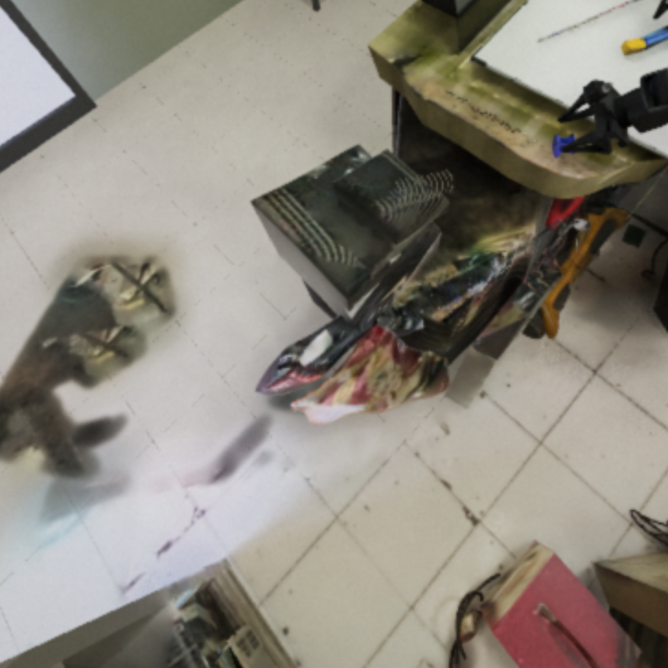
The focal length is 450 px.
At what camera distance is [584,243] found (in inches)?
60.36

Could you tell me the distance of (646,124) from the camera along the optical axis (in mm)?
666

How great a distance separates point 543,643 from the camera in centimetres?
126.9

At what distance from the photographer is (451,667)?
4.746 feet

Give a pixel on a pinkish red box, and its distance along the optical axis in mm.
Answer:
(580, 639), 1264 mm

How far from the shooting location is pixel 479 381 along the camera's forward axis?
4.109ft

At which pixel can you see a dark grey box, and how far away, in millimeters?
(357, 201), 955 millimeters

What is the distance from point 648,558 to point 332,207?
1.30m

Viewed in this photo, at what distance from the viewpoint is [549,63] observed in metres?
0.83

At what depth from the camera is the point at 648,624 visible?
4.108ft

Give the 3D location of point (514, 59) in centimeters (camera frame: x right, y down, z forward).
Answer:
(39.1, -59.5, 83.8)

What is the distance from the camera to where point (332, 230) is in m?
1.02

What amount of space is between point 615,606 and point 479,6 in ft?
5.22

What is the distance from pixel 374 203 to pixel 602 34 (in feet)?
2.00

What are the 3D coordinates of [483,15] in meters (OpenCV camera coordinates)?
(0.355, -0.750, 0.894)
